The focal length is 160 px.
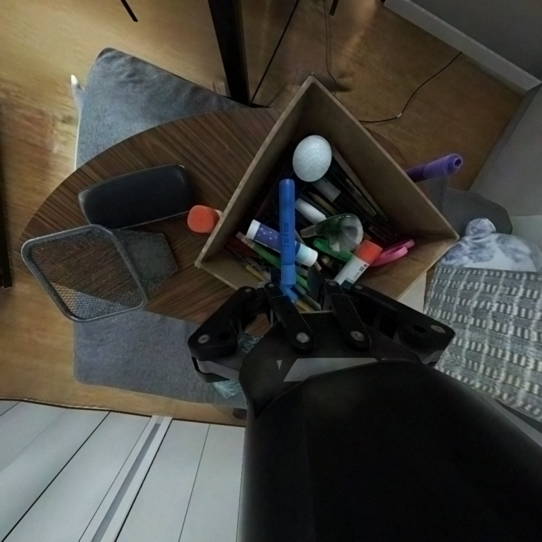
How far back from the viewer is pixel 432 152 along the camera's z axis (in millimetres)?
1085

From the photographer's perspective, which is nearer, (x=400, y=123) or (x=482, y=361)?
(x=482, y=361)

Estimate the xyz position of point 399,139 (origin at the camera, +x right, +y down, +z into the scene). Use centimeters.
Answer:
(85.8, -87.6, 105.4)

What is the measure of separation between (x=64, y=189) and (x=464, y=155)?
199.9cm

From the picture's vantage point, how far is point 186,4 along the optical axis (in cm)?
83.1

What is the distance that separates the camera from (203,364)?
3.00 inches

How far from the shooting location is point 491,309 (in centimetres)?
53.0

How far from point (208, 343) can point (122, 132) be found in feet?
3.018

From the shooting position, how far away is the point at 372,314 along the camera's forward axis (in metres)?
0.118

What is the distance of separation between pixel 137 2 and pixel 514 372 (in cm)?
223.9

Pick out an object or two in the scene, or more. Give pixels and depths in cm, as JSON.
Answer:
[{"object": "mesh bin", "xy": [130, 248], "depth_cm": 26.4}, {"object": "green pencil", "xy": [254, 246], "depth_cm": 20.4}, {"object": "scissors", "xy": [385, 253], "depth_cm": 22.4}, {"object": "black case", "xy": [138, 203], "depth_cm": 21.4}]

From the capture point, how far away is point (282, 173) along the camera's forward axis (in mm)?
190

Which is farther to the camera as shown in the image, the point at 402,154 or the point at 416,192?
the point at 402,154

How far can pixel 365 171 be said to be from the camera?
0.604 feet

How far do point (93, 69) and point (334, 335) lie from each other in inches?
42.92

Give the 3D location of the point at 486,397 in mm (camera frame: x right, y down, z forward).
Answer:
(1033, 607, 754)

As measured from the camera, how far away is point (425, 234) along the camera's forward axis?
21.0 cm

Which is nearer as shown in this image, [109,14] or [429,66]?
[109,14]
